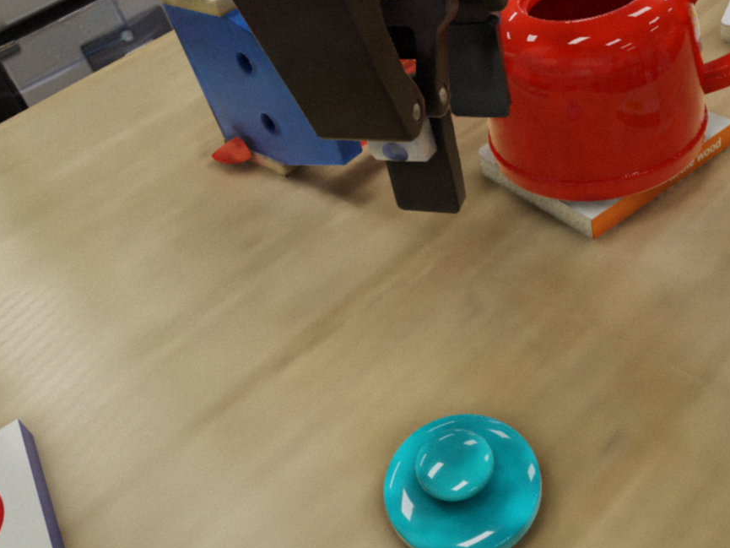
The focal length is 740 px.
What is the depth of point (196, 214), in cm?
46.1
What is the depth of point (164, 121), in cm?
57.8
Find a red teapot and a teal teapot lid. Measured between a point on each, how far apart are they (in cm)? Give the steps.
Red teapot: at (572, 100), depth ≈ 32.2 cm
Teal teapot lid: at (435, 504), depth ≈ 25.5 cm
Gap in the image plane ≈ 16.3 cm
Depth gap = 32.2 − 25.5 = 6.7 cm
Total distance = √(gap in the image plane² + depth gap²) = √(16.3² + 6.7²) = 17.6 cm
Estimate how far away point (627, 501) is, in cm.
25.1
